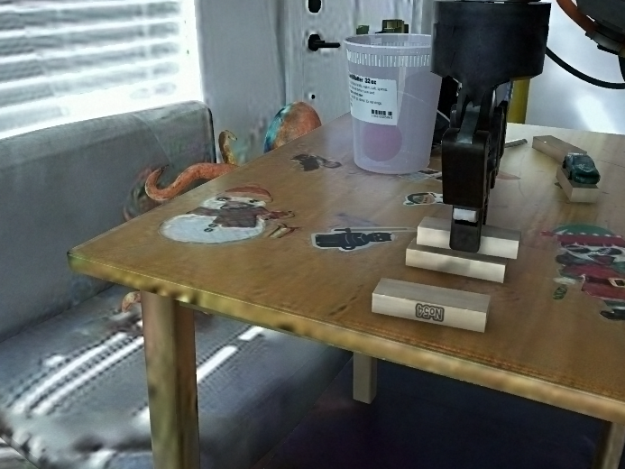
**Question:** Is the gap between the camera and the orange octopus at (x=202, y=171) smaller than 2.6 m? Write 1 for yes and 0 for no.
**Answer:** 1

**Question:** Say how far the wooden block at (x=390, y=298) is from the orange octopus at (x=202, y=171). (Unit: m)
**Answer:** 1.188

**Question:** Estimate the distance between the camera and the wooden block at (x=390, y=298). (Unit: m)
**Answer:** 0.418

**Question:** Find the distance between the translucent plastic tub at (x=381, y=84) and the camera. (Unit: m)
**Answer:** 0.649

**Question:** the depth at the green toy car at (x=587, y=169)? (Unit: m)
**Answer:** 0.615

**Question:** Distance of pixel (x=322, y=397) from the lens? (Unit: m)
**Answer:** 1.180

